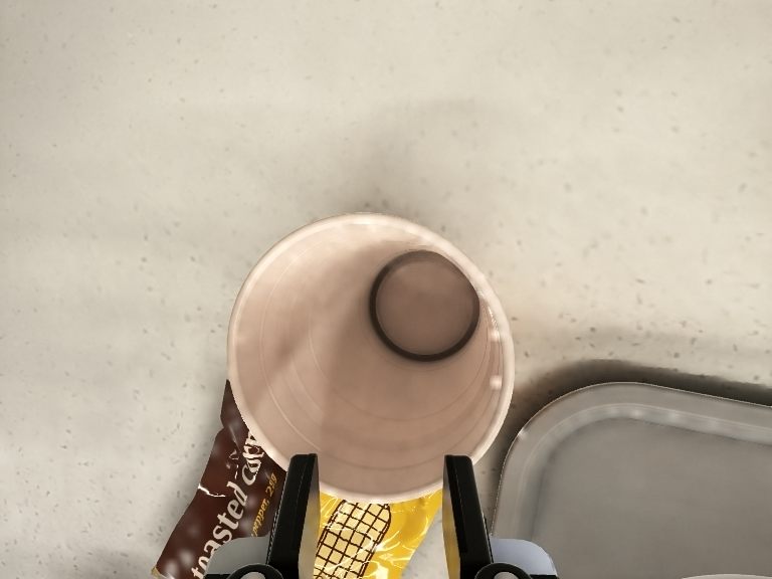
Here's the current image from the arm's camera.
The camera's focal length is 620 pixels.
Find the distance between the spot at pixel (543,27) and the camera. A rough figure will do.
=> 0.28 meters.
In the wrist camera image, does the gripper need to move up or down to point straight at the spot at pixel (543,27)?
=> Up.
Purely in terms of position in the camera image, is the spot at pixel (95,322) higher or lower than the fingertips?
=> Higher.
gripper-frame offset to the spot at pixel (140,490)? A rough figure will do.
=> 0.14 meters to the left, 0.13 meters down, 0.16 meters forward.
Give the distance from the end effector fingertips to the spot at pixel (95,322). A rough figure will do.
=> 0.25 meters.
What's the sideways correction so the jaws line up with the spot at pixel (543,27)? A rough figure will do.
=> 0.07 meters to the right.
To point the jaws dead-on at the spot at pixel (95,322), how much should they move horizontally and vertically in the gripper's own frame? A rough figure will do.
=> 0.16 meters to the left, 0.04 meters down.
